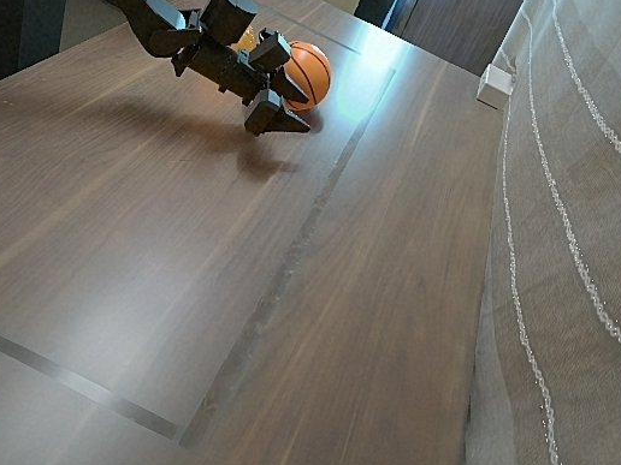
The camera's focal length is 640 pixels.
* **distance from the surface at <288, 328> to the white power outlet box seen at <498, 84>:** 96.2 centimetres
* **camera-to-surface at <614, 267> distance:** 57.3 centimetres
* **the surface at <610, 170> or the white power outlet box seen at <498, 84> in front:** the surface at <610, 170>
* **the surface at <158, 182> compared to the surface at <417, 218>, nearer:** the surface at <158, 182>
